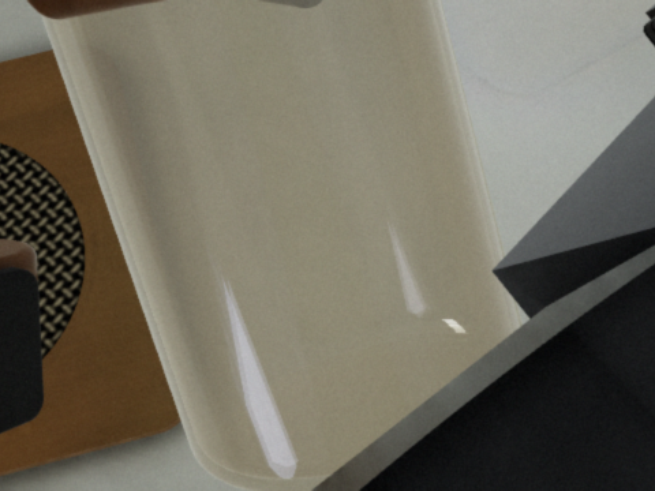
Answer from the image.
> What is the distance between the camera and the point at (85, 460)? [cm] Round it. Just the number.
32
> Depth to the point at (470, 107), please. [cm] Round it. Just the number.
36
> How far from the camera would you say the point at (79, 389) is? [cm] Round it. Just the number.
32
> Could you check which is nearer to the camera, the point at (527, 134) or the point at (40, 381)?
point at (40, 381)
